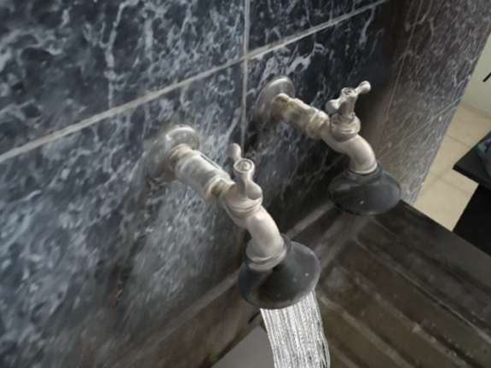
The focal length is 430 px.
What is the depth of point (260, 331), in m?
0.756
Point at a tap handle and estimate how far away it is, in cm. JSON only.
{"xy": [345, 100], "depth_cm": 39.6}
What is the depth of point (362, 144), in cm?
42.0
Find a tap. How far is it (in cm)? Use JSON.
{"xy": [369, 180], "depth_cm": 42.4}
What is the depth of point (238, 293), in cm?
66.3
